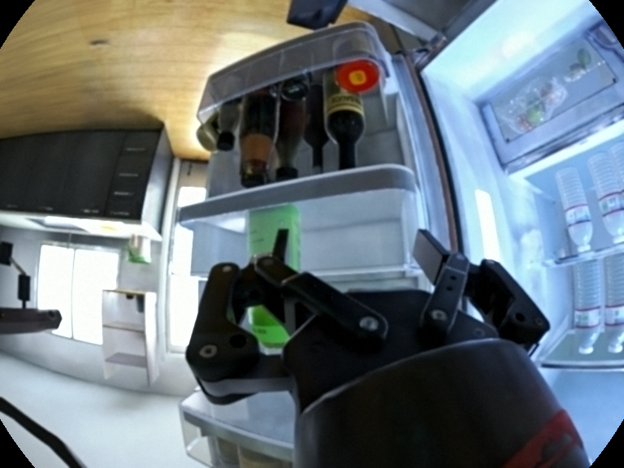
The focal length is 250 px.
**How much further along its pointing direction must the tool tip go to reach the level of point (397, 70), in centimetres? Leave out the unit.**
32

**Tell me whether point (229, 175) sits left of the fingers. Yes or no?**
yes

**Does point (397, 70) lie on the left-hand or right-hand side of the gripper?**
right

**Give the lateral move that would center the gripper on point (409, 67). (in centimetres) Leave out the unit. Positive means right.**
17

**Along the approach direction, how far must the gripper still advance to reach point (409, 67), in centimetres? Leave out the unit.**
33

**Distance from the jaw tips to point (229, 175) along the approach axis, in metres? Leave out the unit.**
0.34

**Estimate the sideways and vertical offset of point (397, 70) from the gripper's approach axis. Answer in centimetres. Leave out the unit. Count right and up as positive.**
[14, 19]

